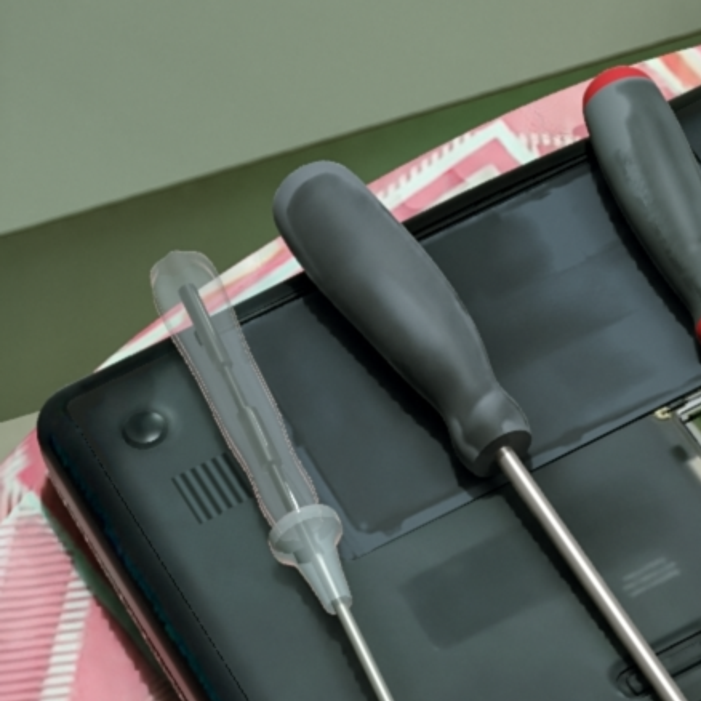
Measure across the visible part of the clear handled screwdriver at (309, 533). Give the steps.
Real span ≈ 1.9 cm
Opposite edges: (273, 552), (339, 519)
Apparent span = √((339 − 273)² + (552 − 519)²) = 74 px
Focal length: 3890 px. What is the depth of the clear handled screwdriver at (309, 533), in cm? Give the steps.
Depth = focal length × real span ÷ apparent span = 3890 × 1.9 ÷ 74 = 99.9 cm
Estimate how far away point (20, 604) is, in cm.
105.6
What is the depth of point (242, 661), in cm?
100.2
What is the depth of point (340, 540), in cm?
102.4
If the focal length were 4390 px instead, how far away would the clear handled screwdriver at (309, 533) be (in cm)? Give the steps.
Depth = focal length × real span ÷ apparent span = 4390 × 1.9 ÷ 74 = 112.7 cm
